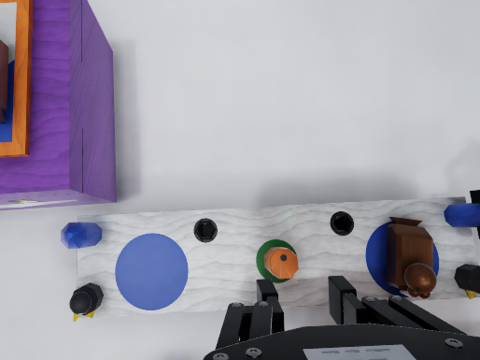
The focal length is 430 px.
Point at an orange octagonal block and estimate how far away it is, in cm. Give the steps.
Pixel: (288, 264)
Opposite edges: (281, 246), (281, 278)
Apparent span = 278 − 246 = 32 px
Real span ≈ 1.6 cm
Depth = focal length × real span / apparent span = 430 × 1.6 / 32 = 21.5 cm
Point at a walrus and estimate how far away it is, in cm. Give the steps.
Pixel: (411, 244)
Opposite edges: (410, 297), (412, 219)
Apparent span = √((412 − 410)² + (297 − 219)²) = 78 px
Real span ≈ 4.4 cm
Depth = focal length × real span / apparent span = 430 × 4.4 / 78 = 24.3 cm
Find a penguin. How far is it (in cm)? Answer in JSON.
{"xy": [468, 282], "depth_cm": 23.1}
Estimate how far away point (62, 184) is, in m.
0.189
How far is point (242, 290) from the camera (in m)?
0.242
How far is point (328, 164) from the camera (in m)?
0.302
